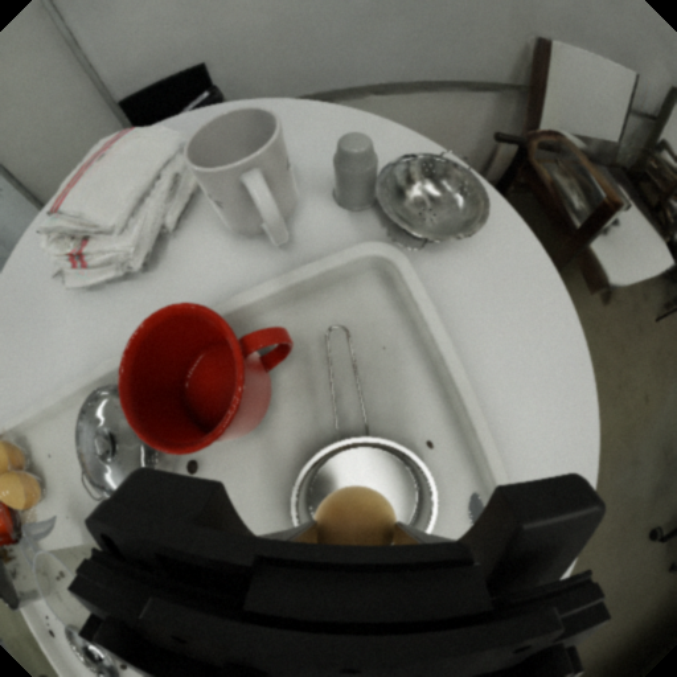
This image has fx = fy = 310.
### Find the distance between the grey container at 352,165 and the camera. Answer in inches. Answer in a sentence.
That's 9.1 inches.

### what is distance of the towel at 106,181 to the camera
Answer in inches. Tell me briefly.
Somewhere near 8.8 inches.

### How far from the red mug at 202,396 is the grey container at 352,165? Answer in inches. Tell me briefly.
approx 8.9 inches

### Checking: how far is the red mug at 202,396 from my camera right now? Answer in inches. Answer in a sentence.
Its depth is about 9.5 inches.

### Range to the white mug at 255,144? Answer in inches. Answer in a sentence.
I'd say 9.9 inches.

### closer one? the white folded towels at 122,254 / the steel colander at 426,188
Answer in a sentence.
The closer one is the white folded towels.

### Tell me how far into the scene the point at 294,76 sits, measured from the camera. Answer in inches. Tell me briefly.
Roughly 20.1 inches.

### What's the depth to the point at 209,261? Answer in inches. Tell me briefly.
Roughly 11.0 inches.

